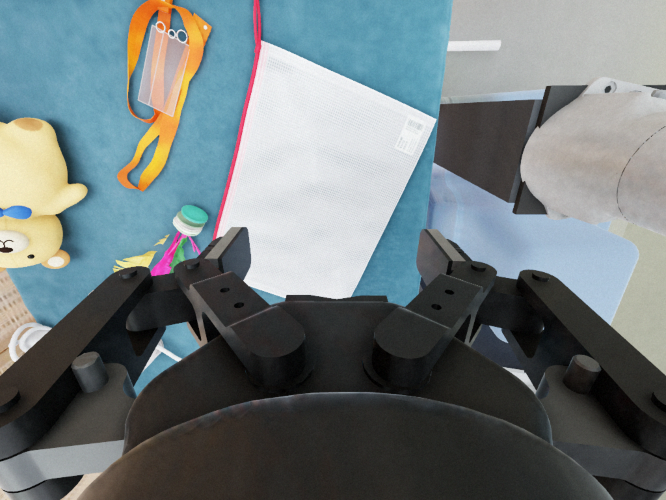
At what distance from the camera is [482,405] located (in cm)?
5.6

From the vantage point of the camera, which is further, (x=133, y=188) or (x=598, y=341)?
(x=133, y=188)

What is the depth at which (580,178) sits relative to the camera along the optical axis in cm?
33.4

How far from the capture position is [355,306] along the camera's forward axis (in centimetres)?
8.4

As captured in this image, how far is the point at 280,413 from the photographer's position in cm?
2.7

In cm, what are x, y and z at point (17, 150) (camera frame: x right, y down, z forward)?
(-37.9, -11.9, 35.3)

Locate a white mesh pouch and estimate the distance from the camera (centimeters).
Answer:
(302,163), 41.4 centimeters

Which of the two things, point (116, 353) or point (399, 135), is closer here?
point (116, 353)

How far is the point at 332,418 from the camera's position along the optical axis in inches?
1.00

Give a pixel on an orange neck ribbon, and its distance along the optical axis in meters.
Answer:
[198,39], 0.353 meters

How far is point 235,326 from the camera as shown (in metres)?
0.06

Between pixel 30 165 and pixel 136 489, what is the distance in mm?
506

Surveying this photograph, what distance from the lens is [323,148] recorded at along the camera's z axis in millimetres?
406

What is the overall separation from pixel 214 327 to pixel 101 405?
30 millimetres

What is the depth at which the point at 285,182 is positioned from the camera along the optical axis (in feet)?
1.40

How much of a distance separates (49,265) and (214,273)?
1.729 ft

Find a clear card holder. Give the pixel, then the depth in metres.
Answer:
(155,73), 0.369 metres

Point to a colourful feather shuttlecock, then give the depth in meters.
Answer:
[191,226], 0.424 meters

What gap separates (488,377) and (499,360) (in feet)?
2.27

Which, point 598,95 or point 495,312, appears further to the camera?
point 598,95

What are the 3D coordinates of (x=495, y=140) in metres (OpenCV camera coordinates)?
(0.266, -0.180, 0.483)
